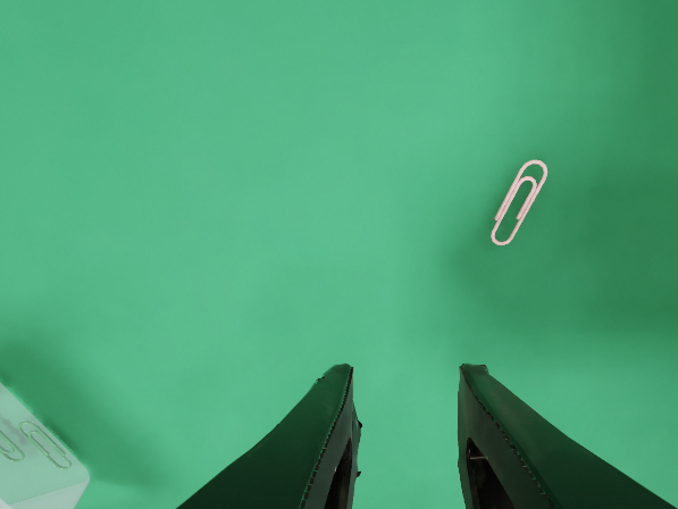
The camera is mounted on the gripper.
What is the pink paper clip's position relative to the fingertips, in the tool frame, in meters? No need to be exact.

Right 0.03 meters, up 0.02 meters, forward 0.06 meters.

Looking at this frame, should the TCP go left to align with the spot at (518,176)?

No.

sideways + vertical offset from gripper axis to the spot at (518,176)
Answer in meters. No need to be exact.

Right 0.04 meters, up 0.03 meters.

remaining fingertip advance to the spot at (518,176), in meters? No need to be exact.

0.06 meters.

